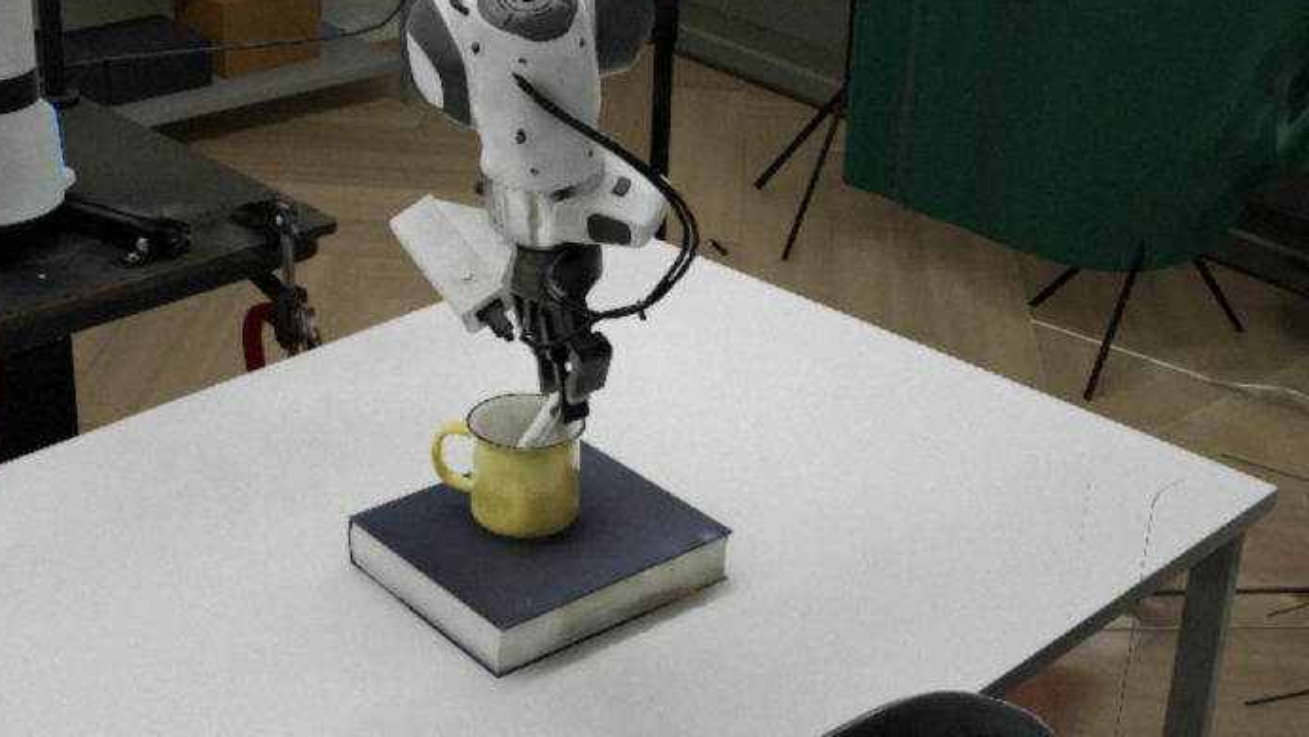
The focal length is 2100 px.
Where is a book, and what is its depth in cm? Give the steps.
Pixel: (654, 552)
Endpoints: (403, 604), (683, 501)
Size in the image = √((683 - 403)² + (604 - 501)²) = 298 px
Physical size ≈ 24.9 cm
Distance from the camera = focal length × physical size / size in the image = 2100 × 24.9 / 298 = 175.5 cm
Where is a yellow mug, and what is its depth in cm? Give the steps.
Pixel: (502, 461)
Endpoints: (432, 457), (579, 470)
Size in the image = √((579 - 432)² + (470 - 457)²) = 148 px
Physical size ≈ 12.3 cm
Distance from the camera = focal length × physical size / size in the image = 2100 × 12.3 / 148 = 174.5 cm
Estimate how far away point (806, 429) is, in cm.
196.2
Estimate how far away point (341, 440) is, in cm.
192.1
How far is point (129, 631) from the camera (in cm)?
163.0
